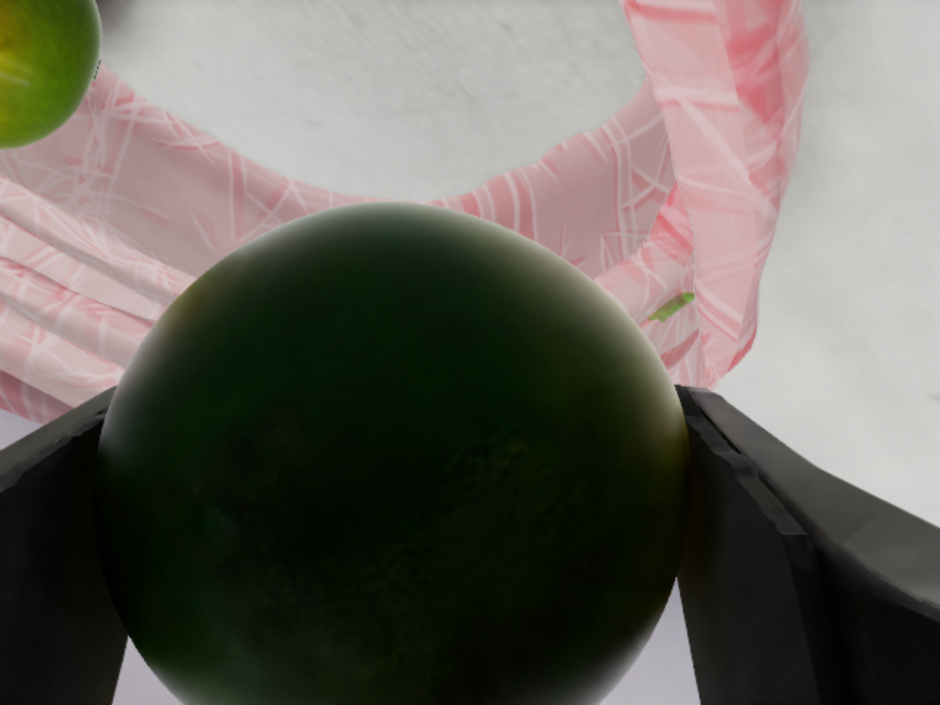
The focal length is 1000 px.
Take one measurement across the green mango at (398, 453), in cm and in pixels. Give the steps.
Real size ≈ 6.6 cm
Edge pixels: (96, 453), (689, 453)
Size in the image = 689 − 96 = 593 px
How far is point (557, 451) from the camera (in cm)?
10.0
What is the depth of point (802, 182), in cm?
31.4
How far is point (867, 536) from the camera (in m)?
0.09
